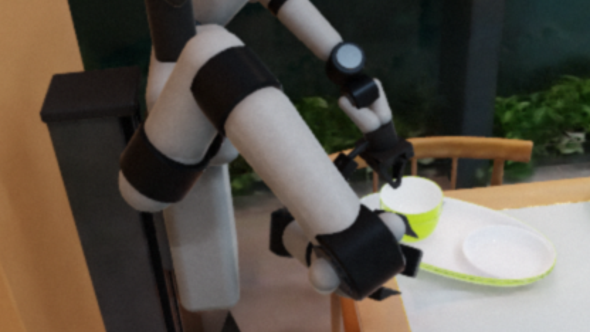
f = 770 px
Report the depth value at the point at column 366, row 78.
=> 1.37 meters.
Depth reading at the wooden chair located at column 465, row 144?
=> 1.72 meters.
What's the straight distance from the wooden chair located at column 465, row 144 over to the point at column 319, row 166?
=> 0.99 meters.
